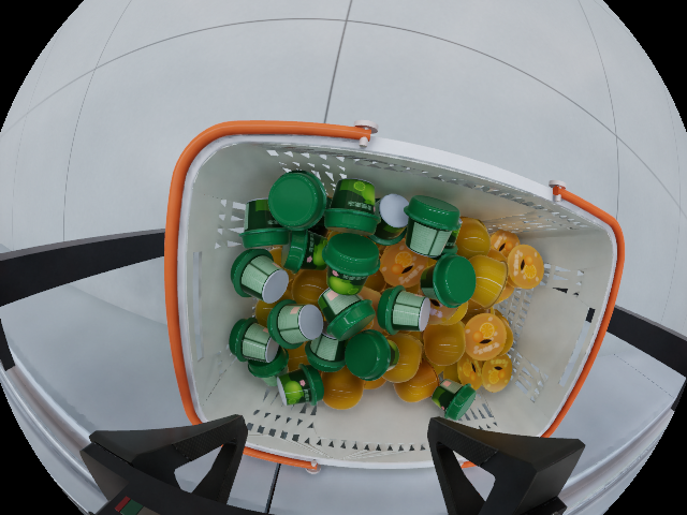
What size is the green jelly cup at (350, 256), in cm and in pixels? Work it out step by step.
Real span ≈ 6.3 cm
Opposite edges: (346, 232), (357, 293)
Apparent span = √((357 - 346)² + (293 - 232)²) = 62 px
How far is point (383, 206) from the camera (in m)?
0.258
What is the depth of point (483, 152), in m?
0.389
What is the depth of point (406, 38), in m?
0.352
